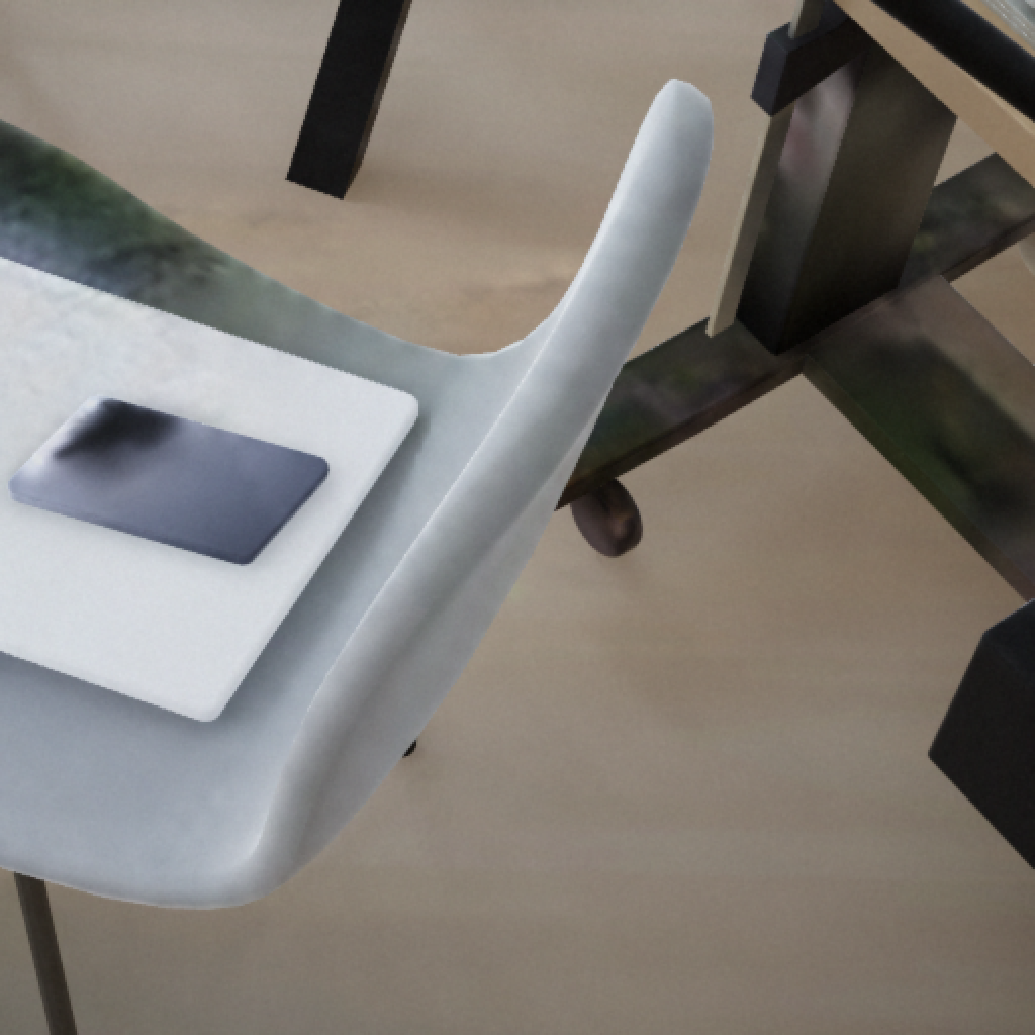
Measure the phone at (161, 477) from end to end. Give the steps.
Real size ≈ 14.1 cm
Edge pixels: (44, 444), (294, 514)
Size in pixels = √((294 − 44)² + (514 − 444)²) = 260 px
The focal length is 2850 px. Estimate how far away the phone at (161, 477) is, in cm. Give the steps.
Depth = focal length × real size ÷ size in pixels = 2850 × 14.1 ÷ 260 = 154.6 cm
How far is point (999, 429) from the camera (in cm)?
213.7
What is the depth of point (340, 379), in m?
1.602
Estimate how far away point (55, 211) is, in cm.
167.3
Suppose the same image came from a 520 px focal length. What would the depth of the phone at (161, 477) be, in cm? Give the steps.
Depth = focal length × real size ÷ size in pixels = 520 × 14.1 ÷ 260 = 28.2 cm
